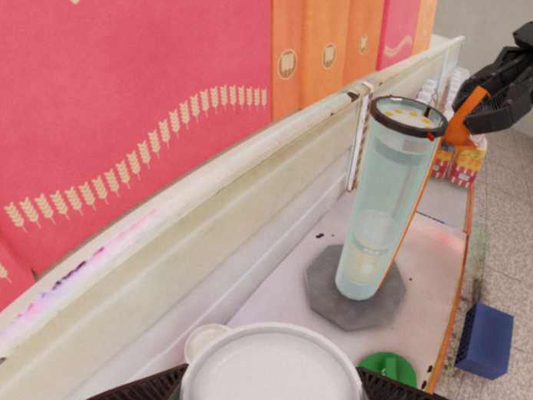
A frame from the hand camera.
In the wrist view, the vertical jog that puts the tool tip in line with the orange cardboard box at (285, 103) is 25.2 centimetres up.
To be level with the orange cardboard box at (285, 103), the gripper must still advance 33.4 centimetres.
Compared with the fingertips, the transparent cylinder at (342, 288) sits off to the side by 8.6 centimetres to the right.
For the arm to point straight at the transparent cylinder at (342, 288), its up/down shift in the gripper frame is 3.6 centimetres down.
